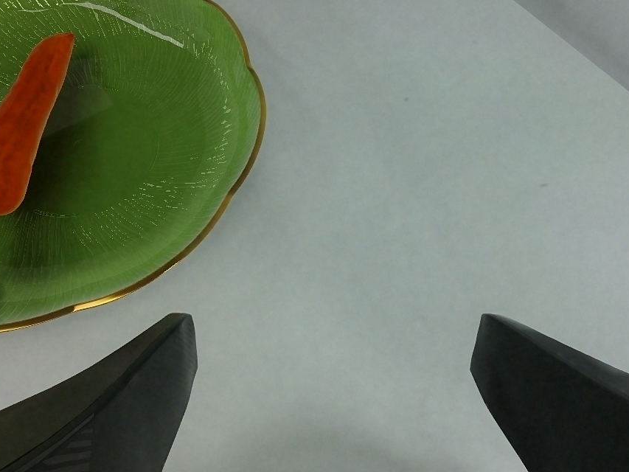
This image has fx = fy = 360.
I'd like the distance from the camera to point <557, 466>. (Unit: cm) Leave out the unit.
7.8

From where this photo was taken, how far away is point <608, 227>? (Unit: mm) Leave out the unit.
246

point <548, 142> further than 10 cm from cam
yes

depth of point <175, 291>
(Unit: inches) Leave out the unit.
8.0

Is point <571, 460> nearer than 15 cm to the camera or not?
yes

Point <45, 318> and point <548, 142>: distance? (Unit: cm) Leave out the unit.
32.9

